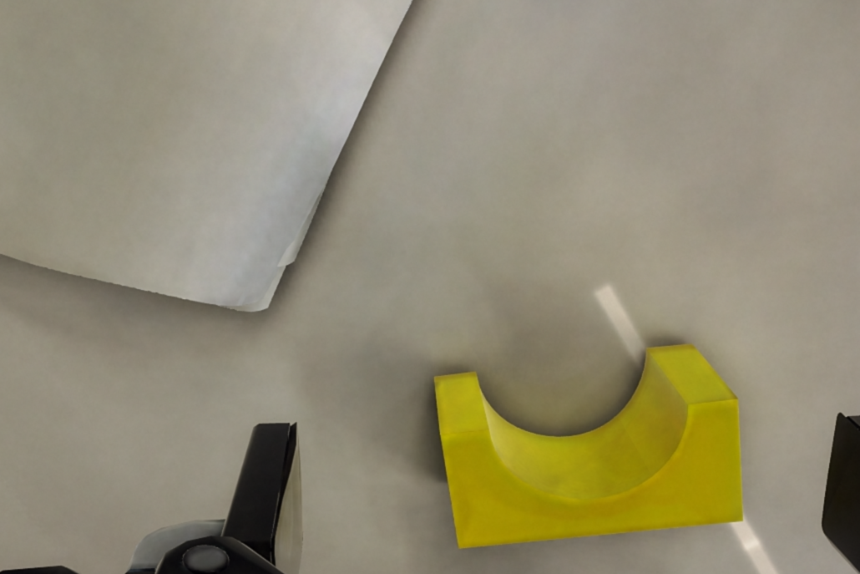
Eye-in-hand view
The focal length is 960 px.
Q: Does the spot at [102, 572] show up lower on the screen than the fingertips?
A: yes
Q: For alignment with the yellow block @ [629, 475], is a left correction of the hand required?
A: no
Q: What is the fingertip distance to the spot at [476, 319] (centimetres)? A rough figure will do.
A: approximately 6 cm
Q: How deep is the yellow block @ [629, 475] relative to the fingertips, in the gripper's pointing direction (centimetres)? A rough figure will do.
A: approximately 3 cm
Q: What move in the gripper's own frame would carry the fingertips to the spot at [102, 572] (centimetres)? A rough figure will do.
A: left by 10 cm, down by 7 cm and forward by 6 cm
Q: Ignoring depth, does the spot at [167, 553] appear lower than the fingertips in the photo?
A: yes
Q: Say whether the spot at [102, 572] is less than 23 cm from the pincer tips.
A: yes
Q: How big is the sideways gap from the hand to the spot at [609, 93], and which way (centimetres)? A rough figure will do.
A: right by 2 cm
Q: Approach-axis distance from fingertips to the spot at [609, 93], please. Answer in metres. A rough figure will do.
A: approximately 0.06 m
